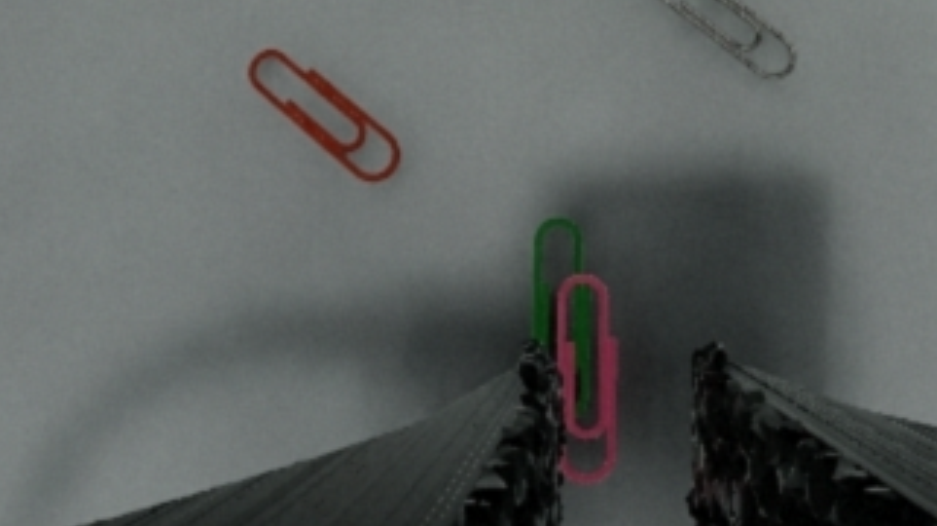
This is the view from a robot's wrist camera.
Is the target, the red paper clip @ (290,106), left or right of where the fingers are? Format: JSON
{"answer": "left"}
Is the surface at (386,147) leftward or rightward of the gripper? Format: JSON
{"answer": "left"}
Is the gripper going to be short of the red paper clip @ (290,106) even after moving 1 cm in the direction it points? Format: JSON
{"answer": true}
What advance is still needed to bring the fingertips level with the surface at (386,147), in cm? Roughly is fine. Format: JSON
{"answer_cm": 3}
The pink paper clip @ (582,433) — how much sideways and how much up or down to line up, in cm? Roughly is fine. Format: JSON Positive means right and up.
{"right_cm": 0, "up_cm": -1}
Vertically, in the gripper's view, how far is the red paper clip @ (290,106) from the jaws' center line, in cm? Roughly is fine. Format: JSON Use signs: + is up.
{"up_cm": 3}
